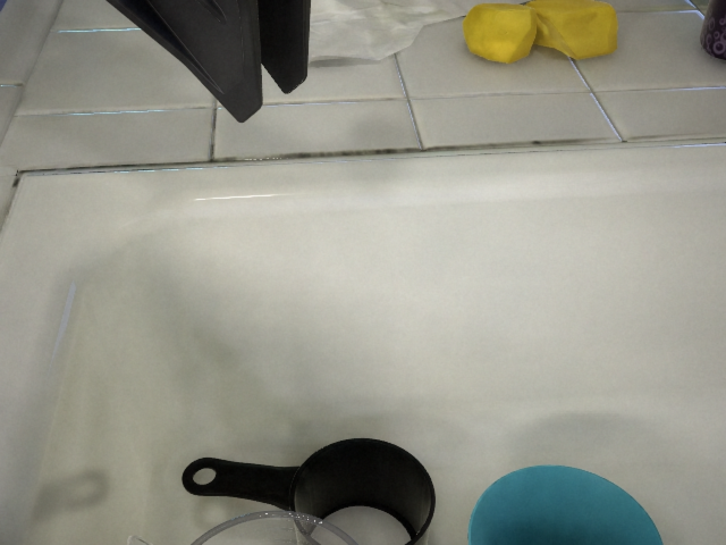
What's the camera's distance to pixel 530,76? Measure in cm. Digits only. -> 51.2
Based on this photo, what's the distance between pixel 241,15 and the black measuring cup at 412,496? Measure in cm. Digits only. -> 30.2
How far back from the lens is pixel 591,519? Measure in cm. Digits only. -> 46.1
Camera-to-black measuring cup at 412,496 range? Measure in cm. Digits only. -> 48.2
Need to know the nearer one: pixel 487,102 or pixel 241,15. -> pixel 241,15
